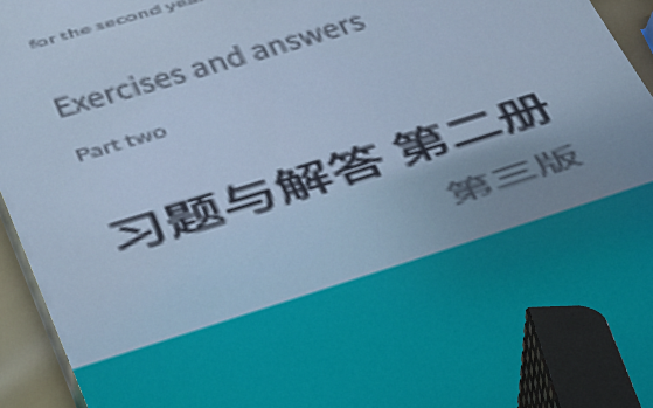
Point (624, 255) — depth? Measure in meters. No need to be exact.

~0.47 m

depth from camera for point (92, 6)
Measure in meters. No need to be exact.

~0.49 m

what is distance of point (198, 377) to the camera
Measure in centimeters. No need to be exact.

~43 cm

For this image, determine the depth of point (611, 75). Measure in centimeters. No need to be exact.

~50 cm

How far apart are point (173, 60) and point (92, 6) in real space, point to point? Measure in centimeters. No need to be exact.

~3 cm

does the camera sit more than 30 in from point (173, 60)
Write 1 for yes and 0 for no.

0

